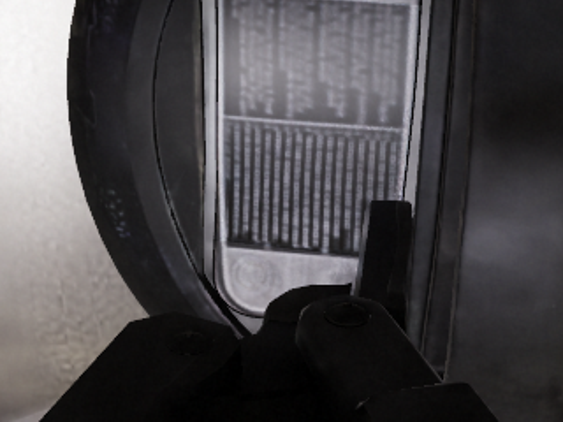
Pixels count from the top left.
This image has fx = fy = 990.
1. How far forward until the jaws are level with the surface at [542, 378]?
24 mm
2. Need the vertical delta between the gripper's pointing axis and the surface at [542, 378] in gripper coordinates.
41 mm down
